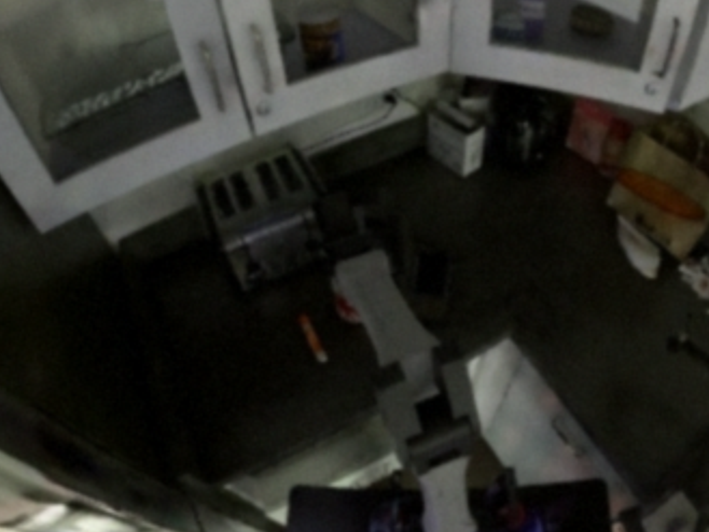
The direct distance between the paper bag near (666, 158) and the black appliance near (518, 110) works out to 0.411 meters.
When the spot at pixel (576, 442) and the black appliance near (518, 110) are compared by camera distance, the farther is the black appliance near (518, 110).
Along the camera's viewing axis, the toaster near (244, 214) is 0.996 meters out.
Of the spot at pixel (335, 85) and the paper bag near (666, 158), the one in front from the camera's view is the spot at pixel (335, 85).
